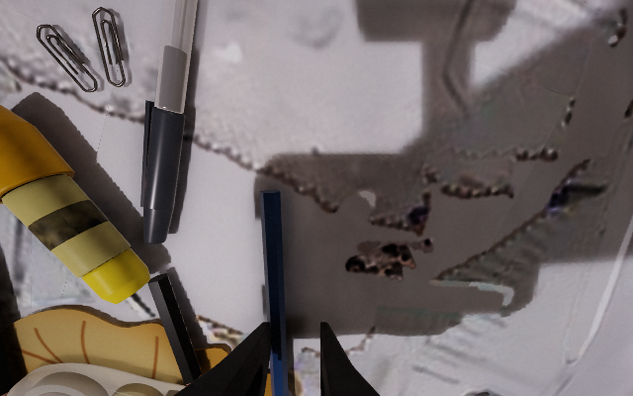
> Using depth, how far is point (163,356) from the pen at (182,49)?
A) 5 inches B) 8 inches
A
> What is the distance between the camera and point (256,106)? Round it.
3 inches
> The pen at (182,49) or the short black pencil at (177,329): which one is farther away from the camera?
A) the short black pencil B) the pen
A
